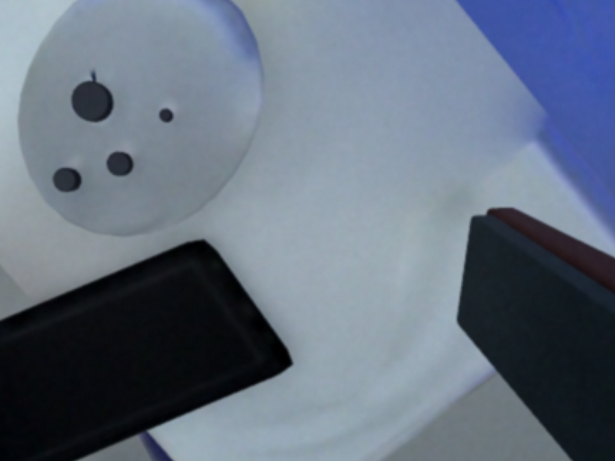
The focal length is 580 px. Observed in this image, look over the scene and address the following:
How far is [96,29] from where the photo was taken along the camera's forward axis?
0.176 metres

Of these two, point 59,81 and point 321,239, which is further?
point 321,239

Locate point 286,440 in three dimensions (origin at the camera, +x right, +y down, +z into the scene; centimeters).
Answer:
(-0.9, 9.0, 24.3)

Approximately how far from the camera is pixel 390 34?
9.12 inches

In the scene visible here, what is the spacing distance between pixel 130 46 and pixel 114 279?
0.092 m

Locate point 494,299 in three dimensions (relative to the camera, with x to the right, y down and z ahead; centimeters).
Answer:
(2.7, 1.0, 8.9)

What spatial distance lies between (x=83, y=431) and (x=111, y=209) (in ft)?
0.344

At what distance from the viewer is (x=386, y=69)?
0.763 feet

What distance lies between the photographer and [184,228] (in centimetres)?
23.2

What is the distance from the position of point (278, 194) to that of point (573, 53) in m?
0.177

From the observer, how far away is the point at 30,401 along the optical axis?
0.733 ft

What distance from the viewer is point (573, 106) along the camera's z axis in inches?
12.30

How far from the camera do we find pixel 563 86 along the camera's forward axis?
12.22 inches

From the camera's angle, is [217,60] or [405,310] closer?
[217,60]

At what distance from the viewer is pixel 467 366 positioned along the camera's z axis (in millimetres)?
246

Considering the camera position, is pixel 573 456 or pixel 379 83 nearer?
pixel 573 456

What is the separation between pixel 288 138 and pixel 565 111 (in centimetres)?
15.8
